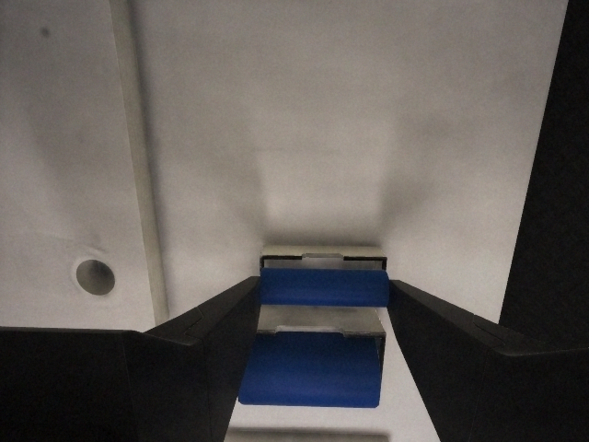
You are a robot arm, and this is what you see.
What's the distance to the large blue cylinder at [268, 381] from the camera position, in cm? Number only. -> 11.2
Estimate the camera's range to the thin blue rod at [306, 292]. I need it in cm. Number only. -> 10.5
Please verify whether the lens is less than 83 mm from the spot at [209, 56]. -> No
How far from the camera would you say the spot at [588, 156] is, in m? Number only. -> 0.124
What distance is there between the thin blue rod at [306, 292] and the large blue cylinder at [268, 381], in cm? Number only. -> 4.2
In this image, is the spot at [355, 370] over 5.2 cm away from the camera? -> Yes
